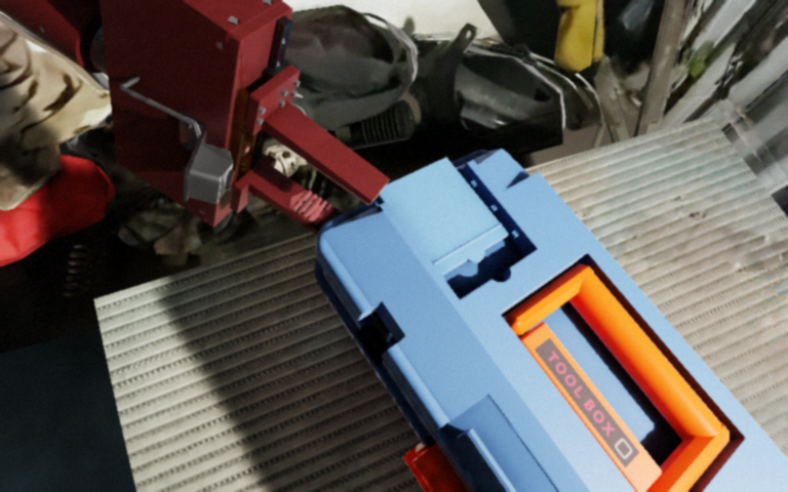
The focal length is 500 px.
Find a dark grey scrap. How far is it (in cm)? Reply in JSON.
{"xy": [519, 119], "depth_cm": 76.7}
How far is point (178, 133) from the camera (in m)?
0.30
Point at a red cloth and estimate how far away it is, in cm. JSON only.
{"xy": [36, 222], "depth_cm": 59.8}
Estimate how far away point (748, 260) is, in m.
0.51
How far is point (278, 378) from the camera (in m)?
0.43
